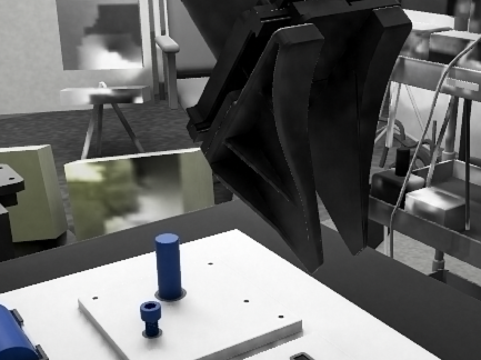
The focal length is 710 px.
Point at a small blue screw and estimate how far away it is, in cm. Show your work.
Pixel: (152, 317)
Endpoints: (150, 301), (150, 336)
Size in the image = 336 - 301 = 35 px
Actual size ≈ 2.2 cm
Distance = focal length · actual size / size in the image = 710 · 2.2 / 35 = 44.6 cm
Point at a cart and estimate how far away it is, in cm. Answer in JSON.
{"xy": [411, 61], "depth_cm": 138.6}
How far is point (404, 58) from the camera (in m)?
1.40
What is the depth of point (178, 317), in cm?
45.6
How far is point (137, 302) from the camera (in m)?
0.47
